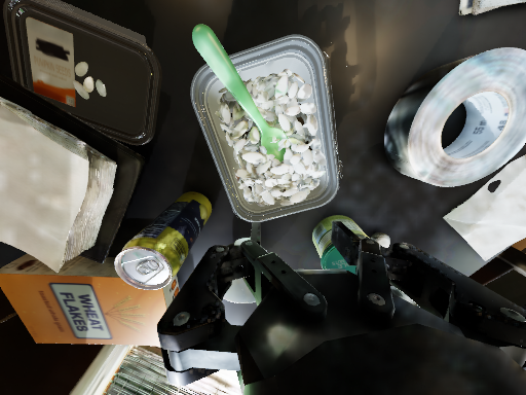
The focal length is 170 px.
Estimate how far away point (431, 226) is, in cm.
31.9
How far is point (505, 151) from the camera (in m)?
0.221
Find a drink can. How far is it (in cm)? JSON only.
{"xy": [153, 260], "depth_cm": 16.5}
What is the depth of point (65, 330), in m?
0.347
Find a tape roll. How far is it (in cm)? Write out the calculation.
Pixel: (488, 92)
Edge pixels: (455, 61), (455, 186)
Apparent size = 186 - 61 = 125 px
Actual size ≈ 15.1 cm
Distance from the camera = focal length × actual size / apparent size = 170 × 15.1 / 125 = 20.5 cm
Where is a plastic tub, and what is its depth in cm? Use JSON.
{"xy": [270, 52], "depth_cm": 17.0}
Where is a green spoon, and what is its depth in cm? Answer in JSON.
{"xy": [210, 41], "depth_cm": 15.2}
